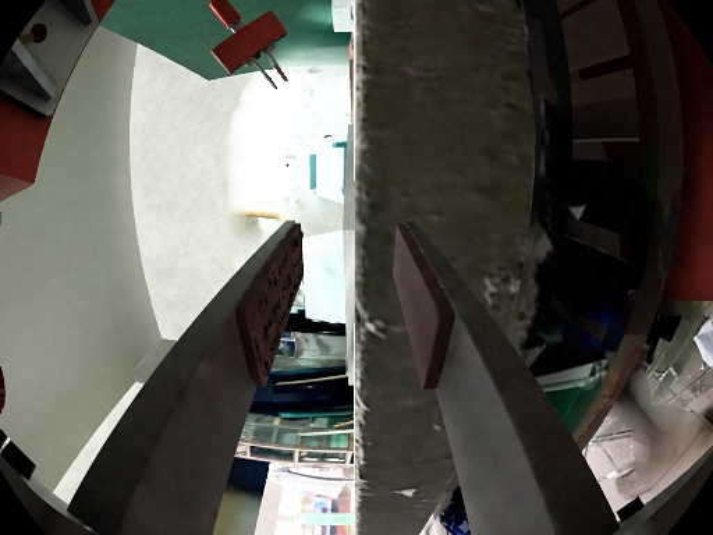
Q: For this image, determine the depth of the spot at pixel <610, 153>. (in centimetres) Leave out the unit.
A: 29.6
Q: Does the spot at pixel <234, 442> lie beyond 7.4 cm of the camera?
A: No
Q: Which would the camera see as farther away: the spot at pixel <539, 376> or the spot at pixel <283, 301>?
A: spot at pixel <539, 376>
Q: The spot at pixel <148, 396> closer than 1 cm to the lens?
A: No
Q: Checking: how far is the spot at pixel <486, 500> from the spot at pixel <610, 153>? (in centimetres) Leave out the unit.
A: 52.2
